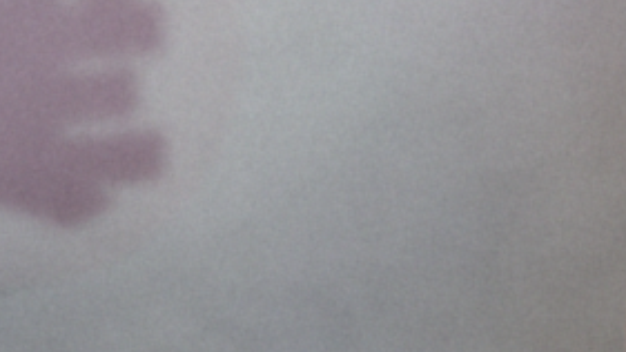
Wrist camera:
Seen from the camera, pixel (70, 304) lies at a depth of 7.1 cm.
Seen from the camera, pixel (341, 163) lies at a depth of 6.8 cm.
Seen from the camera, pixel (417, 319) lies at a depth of 7.2 cm.
